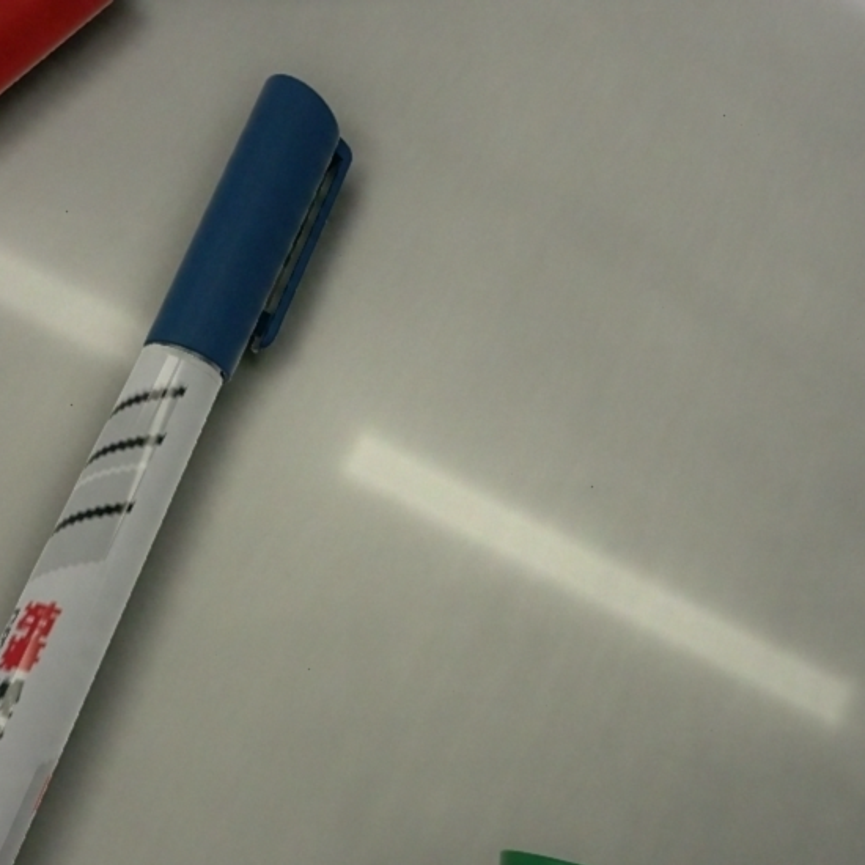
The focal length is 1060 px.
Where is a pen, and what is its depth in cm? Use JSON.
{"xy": [66, 582], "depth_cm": 11.5}
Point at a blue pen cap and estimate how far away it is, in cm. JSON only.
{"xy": [214, 309], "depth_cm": 12.8}
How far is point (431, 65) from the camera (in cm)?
16.2
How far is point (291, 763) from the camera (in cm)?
12.7
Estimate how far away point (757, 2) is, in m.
0.18
